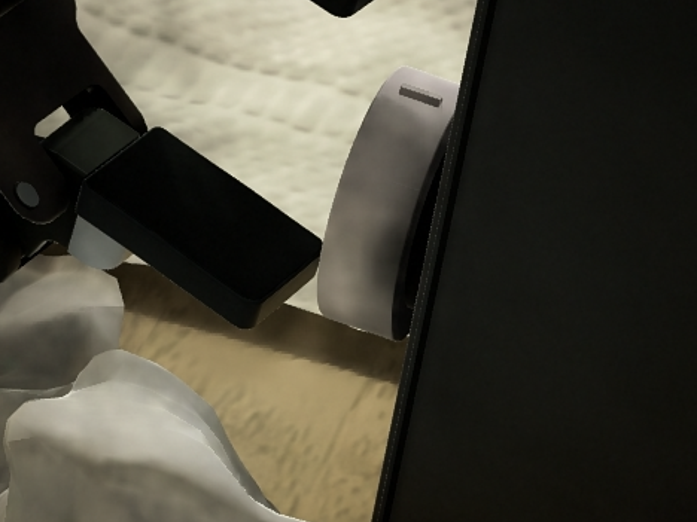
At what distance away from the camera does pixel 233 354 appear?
69.5 centimetres

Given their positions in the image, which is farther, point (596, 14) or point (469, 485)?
point (469, 485)

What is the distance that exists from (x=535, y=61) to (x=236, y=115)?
20.5 centimetres

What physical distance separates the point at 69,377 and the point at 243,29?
0.408 ft

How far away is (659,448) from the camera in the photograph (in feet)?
1.906

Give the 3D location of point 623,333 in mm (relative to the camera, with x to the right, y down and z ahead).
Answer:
(41, 11, 571)

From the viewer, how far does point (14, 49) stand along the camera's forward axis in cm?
64.1

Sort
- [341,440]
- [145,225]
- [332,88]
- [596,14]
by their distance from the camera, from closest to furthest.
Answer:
[596,14] < [145,225] < [341,440] < [332,88]

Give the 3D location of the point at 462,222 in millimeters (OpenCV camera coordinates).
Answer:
(17, -6, 570)

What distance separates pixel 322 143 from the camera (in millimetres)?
742

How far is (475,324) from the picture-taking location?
22.81 inches

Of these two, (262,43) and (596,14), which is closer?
(596,14)

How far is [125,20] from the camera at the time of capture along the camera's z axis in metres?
0.771

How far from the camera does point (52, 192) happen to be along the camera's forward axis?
2.085ft

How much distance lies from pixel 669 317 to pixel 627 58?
44mm

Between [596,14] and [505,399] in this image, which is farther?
[505,399]

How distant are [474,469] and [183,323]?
0.120 m

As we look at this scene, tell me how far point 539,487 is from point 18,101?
113 mm

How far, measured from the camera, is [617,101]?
1.801 ft

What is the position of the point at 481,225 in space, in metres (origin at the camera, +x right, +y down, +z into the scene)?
(0.020, -0.005, 0.569)

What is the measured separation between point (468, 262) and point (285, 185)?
6.23 inches

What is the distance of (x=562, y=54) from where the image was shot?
54.8cm

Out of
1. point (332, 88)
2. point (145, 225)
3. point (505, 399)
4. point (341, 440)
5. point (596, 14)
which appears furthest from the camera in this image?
point (332, 88)
